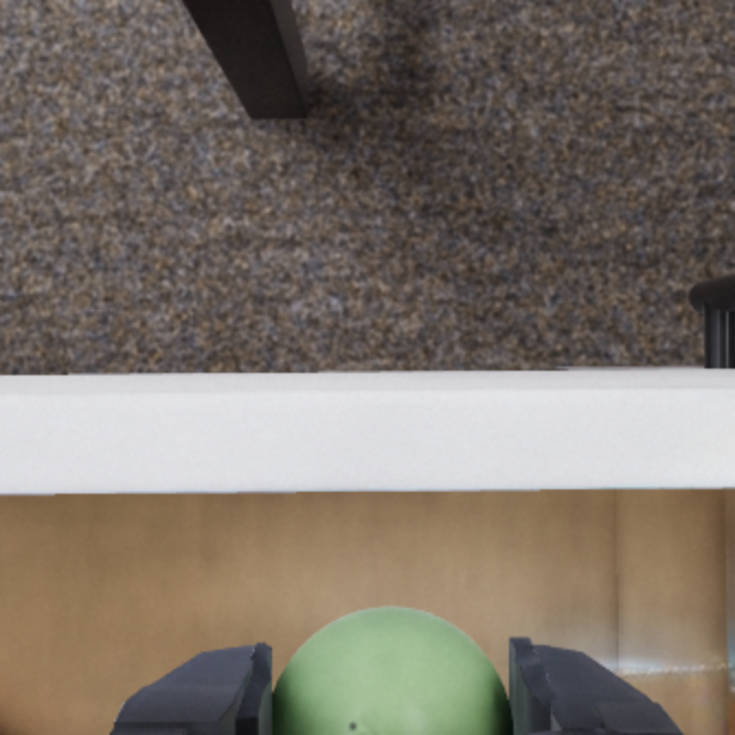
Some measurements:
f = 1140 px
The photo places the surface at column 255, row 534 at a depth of 9.8 inches.
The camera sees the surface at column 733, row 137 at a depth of 26.3 inches.
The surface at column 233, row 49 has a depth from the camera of 20.3 inches.
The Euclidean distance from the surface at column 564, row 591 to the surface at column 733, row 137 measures 19.3 inches.
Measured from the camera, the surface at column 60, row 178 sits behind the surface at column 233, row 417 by 20.5 inches.
